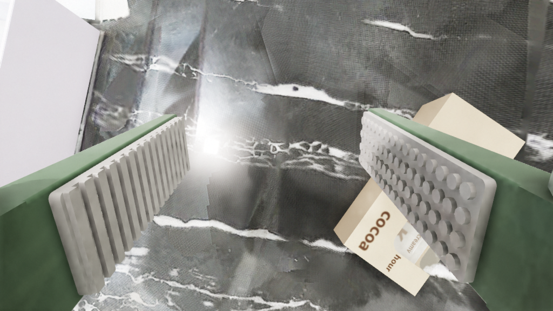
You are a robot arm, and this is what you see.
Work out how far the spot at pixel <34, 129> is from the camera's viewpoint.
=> About 16.1 cm.
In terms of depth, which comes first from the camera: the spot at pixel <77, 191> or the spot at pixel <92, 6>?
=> The spot at pixel <77, 191>.
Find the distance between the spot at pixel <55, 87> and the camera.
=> About 16.9 cm.
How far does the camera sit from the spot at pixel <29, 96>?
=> About 15.4 cm.
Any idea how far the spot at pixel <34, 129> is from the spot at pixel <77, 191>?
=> About 15.2 cm.
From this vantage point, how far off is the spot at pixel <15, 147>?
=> About 15.2 cm.
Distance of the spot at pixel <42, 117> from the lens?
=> About 16.5 cm.
